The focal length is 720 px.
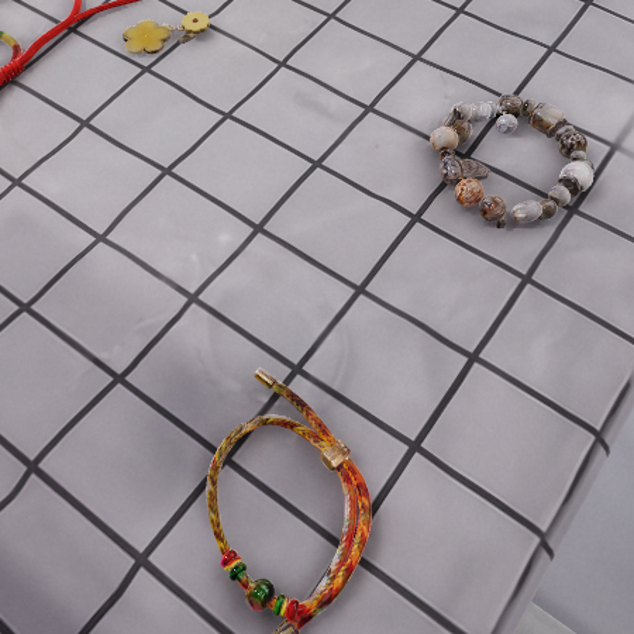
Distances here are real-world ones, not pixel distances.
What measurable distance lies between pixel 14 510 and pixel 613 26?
31.9cm

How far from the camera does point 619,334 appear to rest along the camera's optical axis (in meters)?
0.252

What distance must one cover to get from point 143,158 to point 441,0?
0.163 meters

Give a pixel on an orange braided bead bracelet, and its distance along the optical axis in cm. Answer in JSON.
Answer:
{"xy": [338, 574], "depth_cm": 20.9}

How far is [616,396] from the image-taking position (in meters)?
0.241

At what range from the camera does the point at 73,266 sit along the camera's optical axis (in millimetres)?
262

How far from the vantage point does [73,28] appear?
0.324m

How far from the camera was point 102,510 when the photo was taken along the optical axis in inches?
8.62

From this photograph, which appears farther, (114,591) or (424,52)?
(424,52)

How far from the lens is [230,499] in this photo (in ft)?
0.732

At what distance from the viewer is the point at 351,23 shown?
0.327m

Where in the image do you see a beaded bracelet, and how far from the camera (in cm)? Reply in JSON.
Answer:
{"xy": [574, 172], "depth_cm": 27.2}

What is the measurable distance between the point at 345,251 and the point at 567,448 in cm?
10.2

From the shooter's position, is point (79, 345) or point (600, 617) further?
point (600, 617)

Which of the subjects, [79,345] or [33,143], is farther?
[33,143]

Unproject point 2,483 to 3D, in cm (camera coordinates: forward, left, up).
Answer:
(22.5, 9.9, -5.3)

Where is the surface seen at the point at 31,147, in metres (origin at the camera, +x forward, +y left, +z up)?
(0.291, 0.119, 0.071)

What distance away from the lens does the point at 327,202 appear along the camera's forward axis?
0.277m

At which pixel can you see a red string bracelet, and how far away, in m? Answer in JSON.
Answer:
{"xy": [33, 48], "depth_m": 0.311}

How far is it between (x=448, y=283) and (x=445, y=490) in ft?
0.246
